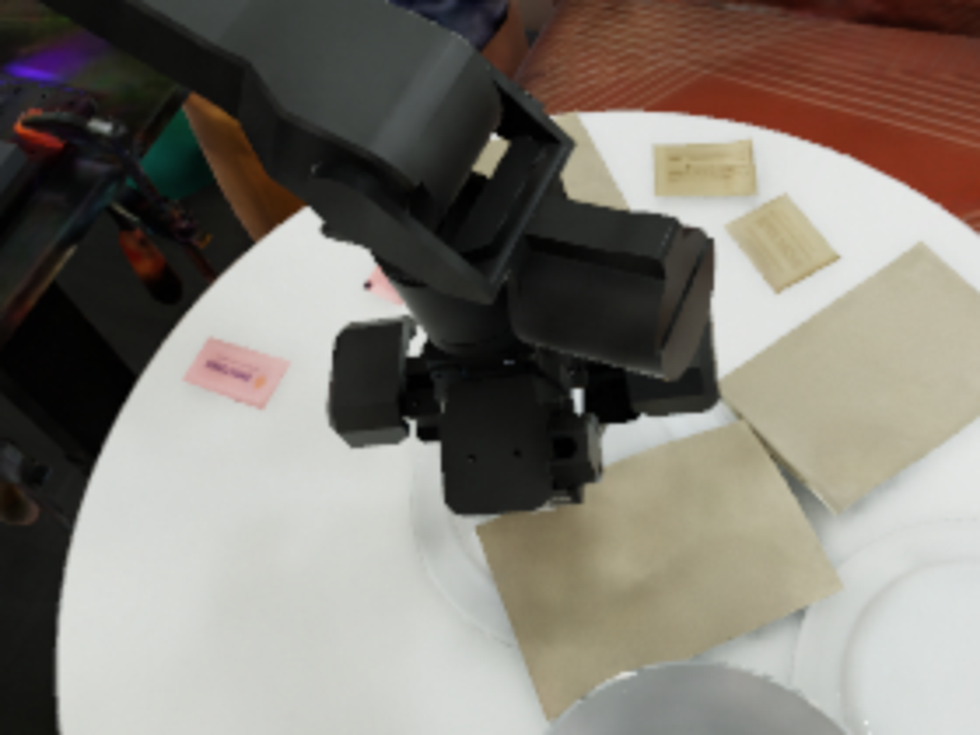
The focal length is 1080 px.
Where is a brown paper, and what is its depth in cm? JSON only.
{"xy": [894, 411], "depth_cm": 60.7}
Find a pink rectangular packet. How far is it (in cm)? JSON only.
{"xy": [236, 372], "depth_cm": 68.4}
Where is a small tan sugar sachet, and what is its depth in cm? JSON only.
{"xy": [768, 239], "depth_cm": 68.3}
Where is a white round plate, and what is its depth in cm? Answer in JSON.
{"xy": [971, 628], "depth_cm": 52.6}
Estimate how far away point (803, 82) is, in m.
1.127
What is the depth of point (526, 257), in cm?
39.1
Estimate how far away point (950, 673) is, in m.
0.516
